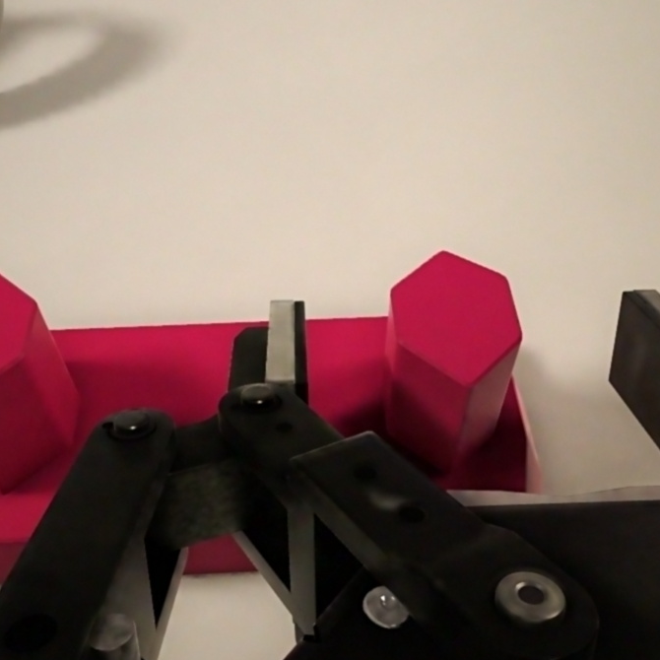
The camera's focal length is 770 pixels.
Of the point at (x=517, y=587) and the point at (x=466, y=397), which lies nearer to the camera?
The point at (x=517, y=587)

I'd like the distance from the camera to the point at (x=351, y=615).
3.2 inches

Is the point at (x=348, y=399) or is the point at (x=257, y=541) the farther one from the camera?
The point at (x=348, y=399)

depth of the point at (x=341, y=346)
7.5 inches

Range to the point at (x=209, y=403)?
7.1 inches

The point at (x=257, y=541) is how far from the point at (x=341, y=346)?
3.1 inches

